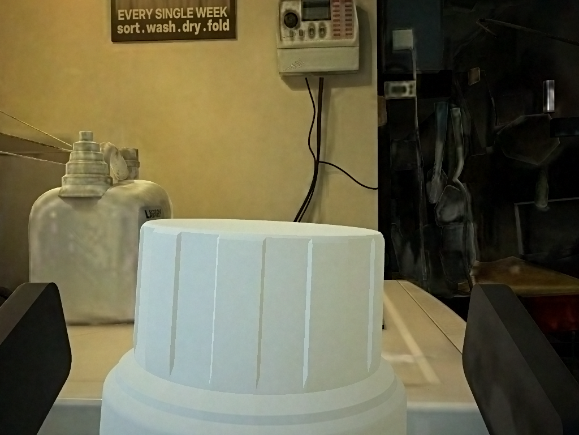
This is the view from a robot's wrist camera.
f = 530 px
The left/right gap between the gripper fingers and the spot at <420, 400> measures one hundred nine millimetres right.
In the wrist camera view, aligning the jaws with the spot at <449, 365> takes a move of one hundred fifty-nine millimetres right and two hundred seventy-eight millimetres down.
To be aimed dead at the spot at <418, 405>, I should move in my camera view down.
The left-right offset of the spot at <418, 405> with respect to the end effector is one hundred five millimetres right.
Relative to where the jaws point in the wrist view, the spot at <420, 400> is two hundred forty-three millimetres down.
